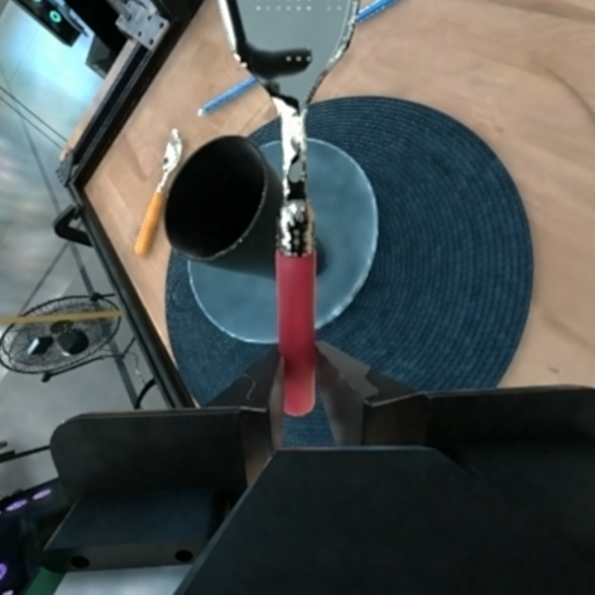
(1) how far in front of the tool tip is the black cup at column 241, row 206, along the approach
A rough figure will do.
Solution: 0.12 metres
(2) The gripper must shift which way to line up with the blue straw at column 375, row 8, left or right?
Solution: right
(3) From the tips of the fingers, how far forward along the approach axis is the blue straw at column 375, row 8? A rough figure will do.
Solution: 0.24 metres
(4) For the fingers to point straight at the black cup at column 241, row 206, how much horizontal and vertical travel is needed? A rough figure will do.
Solution: left 0.04 metres, up 0.07 metres
